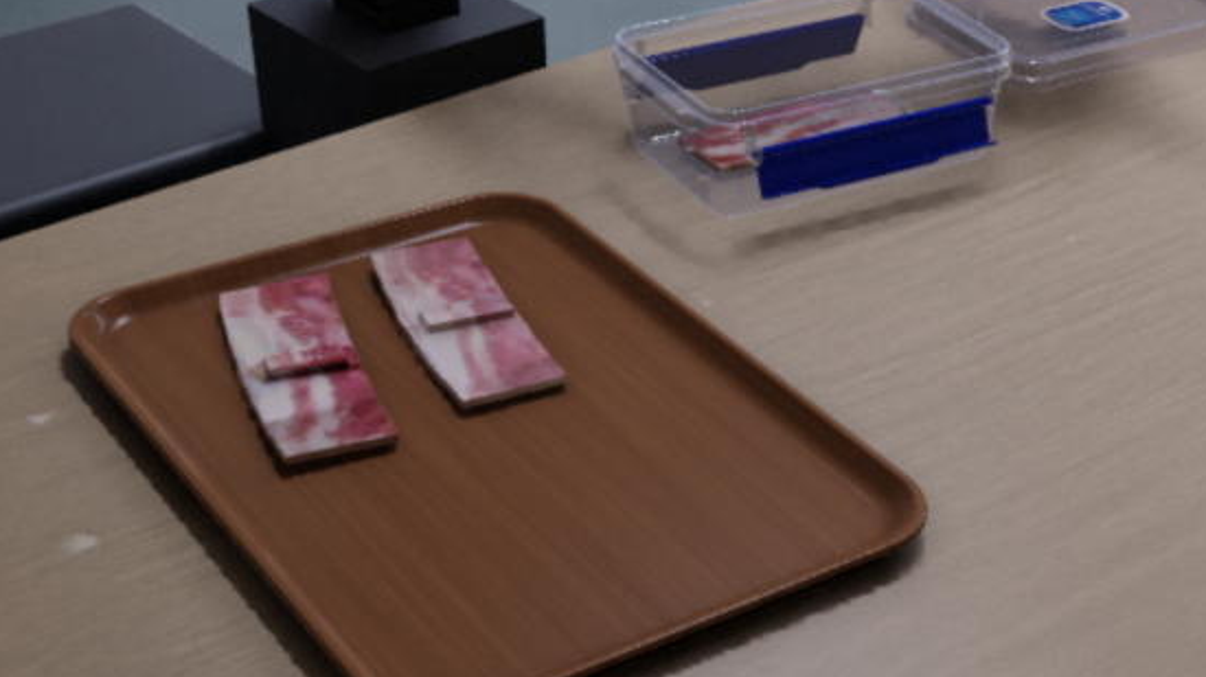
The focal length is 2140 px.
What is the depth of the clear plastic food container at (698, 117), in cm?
123.0
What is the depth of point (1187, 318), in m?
1.123
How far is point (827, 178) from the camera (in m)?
1.187
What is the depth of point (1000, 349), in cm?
108.9
